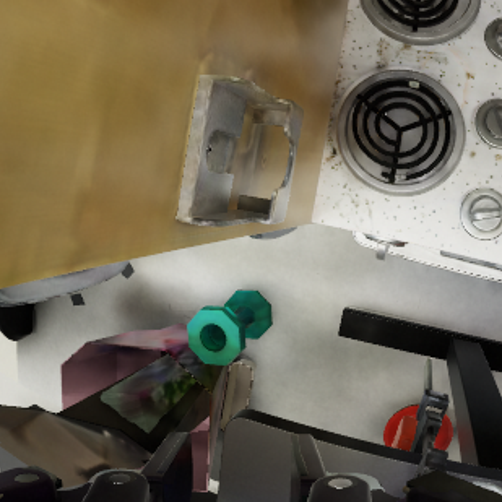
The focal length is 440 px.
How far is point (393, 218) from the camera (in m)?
0.437
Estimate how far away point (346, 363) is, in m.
1.068
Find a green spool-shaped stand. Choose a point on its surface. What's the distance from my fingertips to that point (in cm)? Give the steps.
Where the fingertips would meet: at (240, 467), depth: about 12.3 cm
Green spool-shaped stand: at (216, 335), depth: about 99.5 cm
Forward = object depth - fingertip depth = 99.5 - 12.3 = 87.2 cm
Right of the fingertips: about -10.9 cm
Down from the fingertips: about 8.2 cm
Straight-line distance = sqrt(forward^2 + right^2 + down^2) = sqrt(87.2^2 + (-10.9)^2 + 8.2^2) = 88.3 cm
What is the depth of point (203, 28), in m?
0.175
